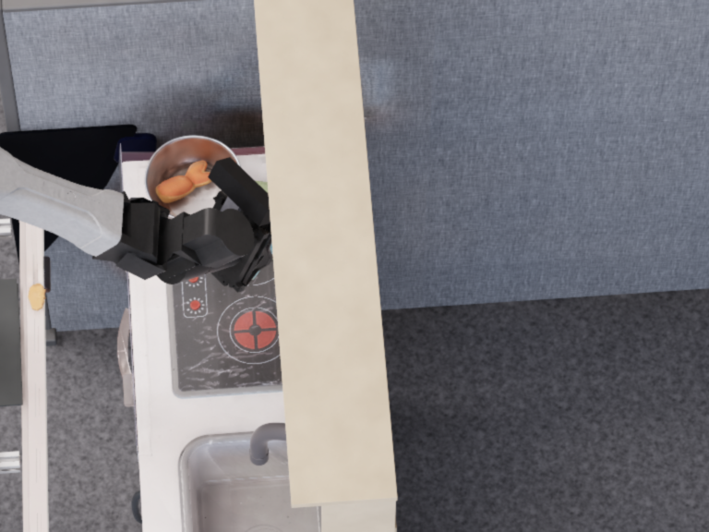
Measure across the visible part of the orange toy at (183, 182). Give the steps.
Real size ≈ 6.8 cm
Opposite edges: (158, 196), (204, 171)
Size in pixels = √((204 − 158)² + (196 − 171)²) = 52 px
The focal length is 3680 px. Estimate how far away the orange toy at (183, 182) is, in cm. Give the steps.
Depth = focal length × real size / size in pixels = 3680 × 6.8 / 52 = 481.2 cm
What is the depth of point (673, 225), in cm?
502.8
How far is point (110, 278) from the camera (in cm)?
503.4
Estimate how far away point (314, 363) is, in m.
3.973
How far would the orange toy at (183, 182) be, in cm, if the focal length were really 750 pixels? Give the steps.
Depth = focal length × real size / size in pixels = 750 × 6.8 / 52 = 98.1 cm
